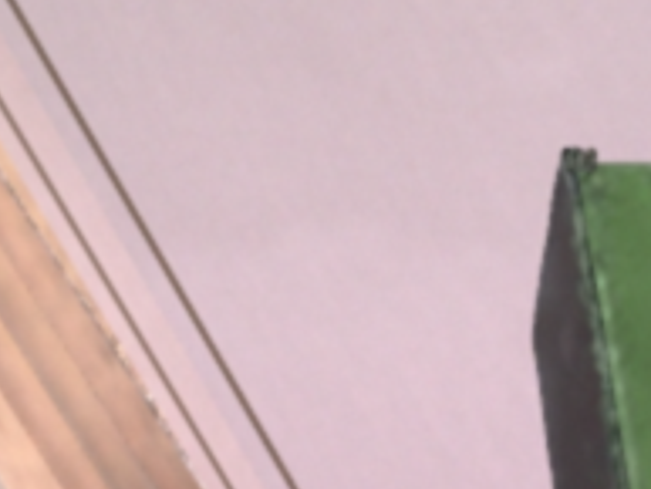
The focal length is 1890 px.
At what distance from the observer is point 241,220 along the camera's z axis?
395mm

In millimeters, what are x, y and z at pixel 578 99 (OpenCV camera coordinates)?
(37, -21, 275)

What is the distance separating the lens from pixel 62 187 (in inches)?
20.95

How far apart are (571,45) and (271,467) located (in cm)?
20.9

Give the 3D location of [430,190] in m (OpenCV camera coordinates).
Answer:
(0.018, -0.009, 0.324)

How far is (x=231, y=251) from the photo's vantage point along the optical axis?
0.407m

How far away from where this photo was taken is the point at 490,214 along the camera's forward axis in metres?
0.312

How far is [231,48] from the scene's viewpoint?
35.7 centimetres

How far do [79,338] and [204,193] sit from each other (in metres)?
0.368

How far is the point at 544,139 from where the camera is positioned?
288 mm

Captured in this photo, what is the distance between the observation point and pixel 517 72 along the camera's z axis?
284mm

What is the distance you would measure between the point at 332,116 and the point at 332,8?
0.086ft

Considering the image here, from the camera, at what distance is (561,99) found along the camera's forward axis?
27.8 cm

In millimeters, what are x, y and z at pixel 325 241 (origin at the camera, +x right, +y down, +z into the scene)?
(0, -1, 367)

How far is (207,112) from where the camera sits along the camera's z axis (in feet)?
1.247
